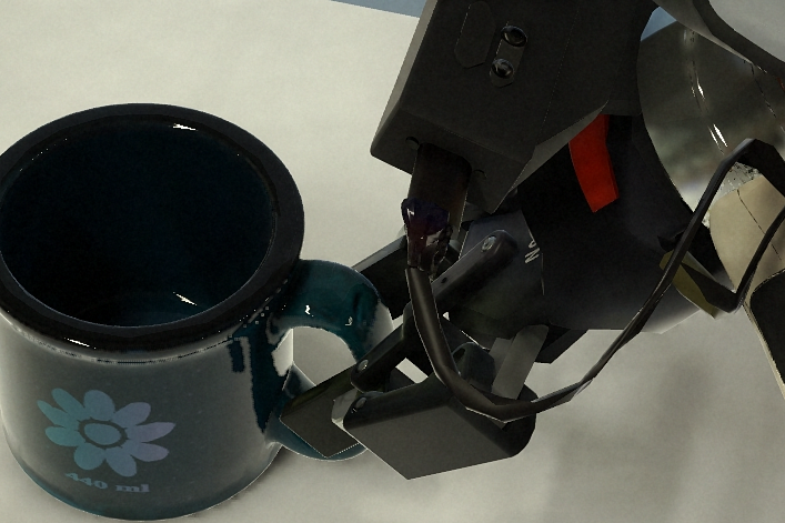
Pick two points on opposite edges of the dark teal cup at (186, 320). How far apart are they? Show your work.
Real size: about 13.0 cm
Edges: (143, 103), (223, 501)
Apparent size = sqrt((223 - 143)^2 + (501 - 103)^2) = 406 px
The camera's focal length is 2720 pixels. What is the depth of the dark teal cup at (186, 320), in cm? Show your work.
Distance = focal length * real size / apparent size = 2720 * 13.0 / 406 = 87.1 cm
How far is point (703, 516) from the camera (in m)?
0.874
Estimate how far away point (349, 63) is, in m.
1.011
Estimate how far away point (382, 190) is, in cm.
96.8
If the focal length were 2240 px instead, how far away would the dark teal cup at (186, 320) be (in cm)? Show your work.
Distance = focal length * real size / apparent size = 2240 * 13.0 / 406 = 71.7 cm
